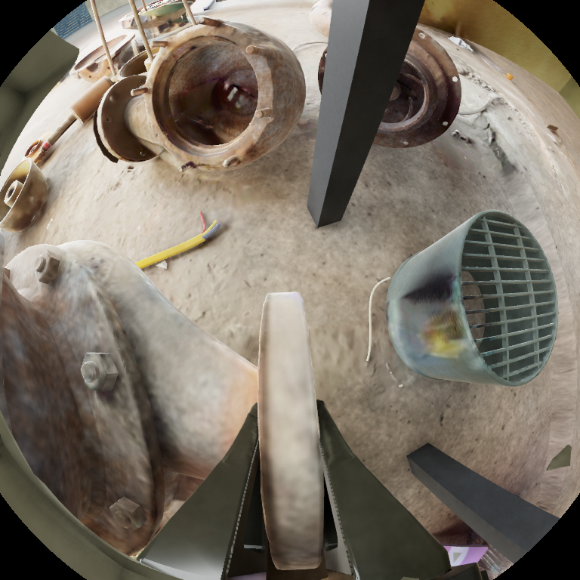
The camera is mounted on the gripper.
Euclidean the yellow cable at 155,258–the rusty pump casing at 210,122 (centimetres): 29.4
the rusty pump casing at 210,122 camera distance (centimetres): 39.5
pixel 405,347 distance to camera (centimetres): 31.7
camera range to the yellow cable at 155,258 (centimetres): 36.9
